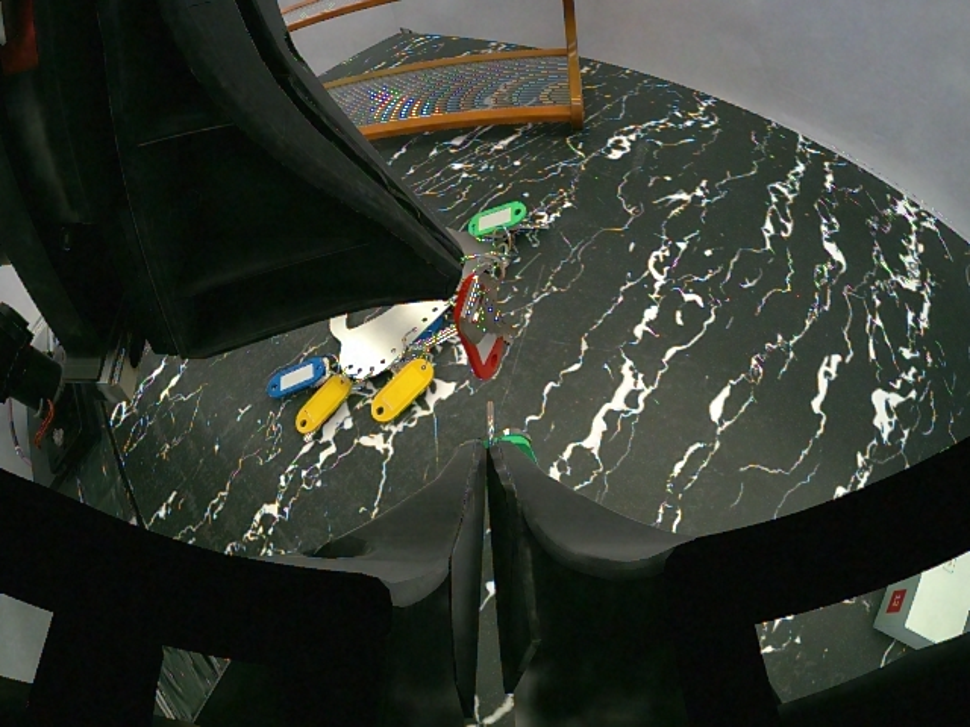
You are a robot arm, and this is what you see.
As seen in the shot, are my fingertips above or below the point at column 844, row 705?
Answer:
above
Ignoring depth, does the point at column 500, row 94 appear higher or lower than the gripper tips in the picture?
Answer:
higher
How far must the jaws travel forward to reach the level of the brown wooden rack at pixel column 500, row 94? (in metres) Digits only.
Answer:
0.424
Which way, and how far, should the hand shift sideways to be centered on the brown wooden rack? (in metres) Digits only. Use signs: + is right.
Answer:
0.016
